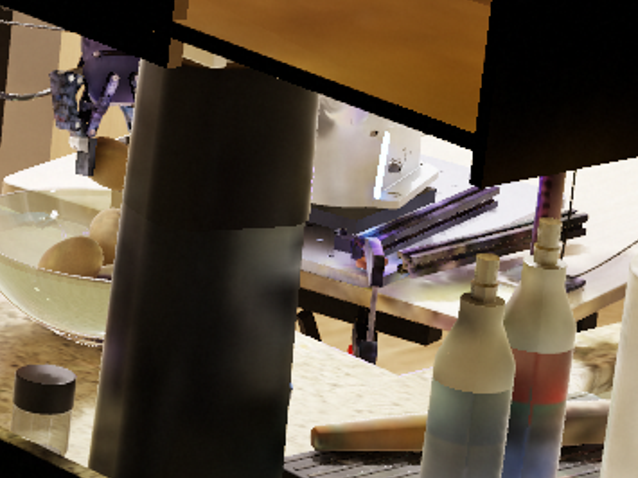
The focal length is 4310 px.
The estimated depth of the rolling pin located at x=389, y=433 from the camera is 3.96 meters.
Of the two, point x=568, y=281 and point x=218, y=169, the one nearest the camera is point x=218, y=169.
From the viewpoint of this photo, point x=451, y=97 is 3.31 meters away.
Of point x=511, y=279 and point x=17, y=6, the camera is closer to point x=17, y=6.
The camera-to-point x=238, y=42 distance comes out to 3.39 meters.
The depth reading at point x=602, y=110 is 3.30 meters.
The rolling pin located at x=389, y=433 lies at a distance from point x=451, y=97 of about 0.72 meters.
